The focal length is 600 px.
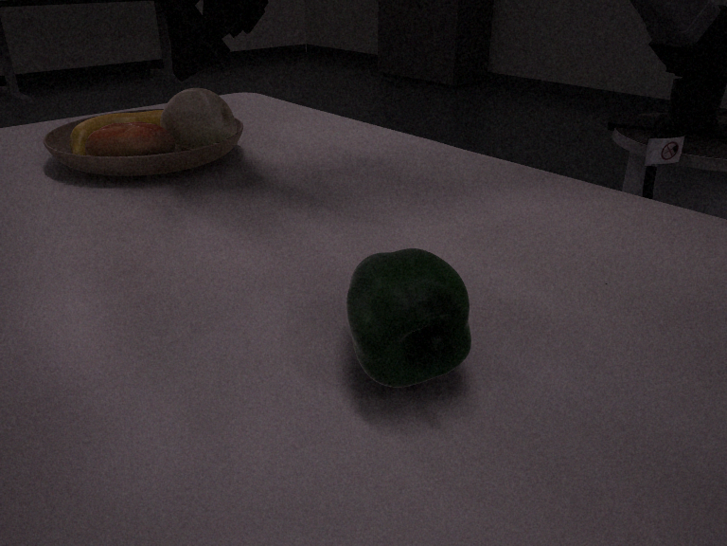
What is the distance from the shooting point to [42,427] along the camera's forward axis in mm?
305

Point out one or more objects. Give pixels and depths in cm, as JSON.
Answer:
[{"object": "green bell pepper", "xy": [424, 335], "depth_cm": 31.6}, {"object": "beige plate", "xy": [122, 168], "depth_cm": 62.3}]

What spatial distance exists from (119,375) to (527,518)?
0.23 meters

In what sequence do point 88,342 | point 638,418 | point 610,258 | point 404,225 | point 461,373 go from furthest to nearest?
1. point 404,225
2. point 610,258
3. point 88,342
4. point 461,373
5. point 638,418

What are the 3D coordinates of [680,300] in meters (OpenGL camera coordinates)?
(0.221, -0.020, -0.419)

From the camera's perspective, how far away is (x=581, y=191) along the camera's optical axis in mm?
618

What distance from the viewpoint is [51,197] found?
0.60 meters

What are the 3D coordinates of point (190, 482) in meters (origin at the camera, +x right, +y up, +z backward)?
(-0.079, -0.095, -0.274)

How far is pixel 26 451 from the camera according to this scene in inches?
11.44

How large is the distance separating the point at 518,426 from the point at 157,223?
0.37 m

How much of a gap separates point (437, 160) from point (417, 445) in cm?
47.2

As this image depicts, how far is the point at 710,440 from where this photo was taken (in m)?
0.30

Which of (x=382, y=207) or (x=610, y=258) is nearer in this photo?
(x=610, y=258)

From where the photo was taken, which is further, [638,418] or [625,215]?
[625,215]

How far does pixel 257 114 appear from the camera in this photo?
3.020ft

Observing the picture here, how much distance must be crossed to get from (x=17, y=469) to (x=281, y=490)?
0.12 meters

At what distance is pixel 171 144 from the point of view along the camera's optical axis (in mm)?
668

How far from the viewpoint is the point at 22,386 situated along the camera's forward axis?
0.34 m
